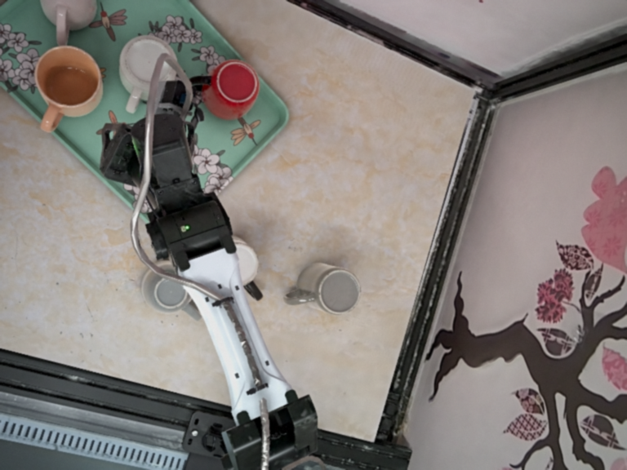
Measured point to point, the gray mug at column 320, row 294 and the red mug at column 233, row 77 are 36.8 centimeters apart.
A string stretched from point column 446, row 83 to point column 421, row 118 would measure 8.8 centimeters.
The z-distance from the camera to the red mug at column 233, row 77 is 95.2 centimeters.
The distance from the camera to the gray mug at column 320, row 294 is 96.7 centimeters.
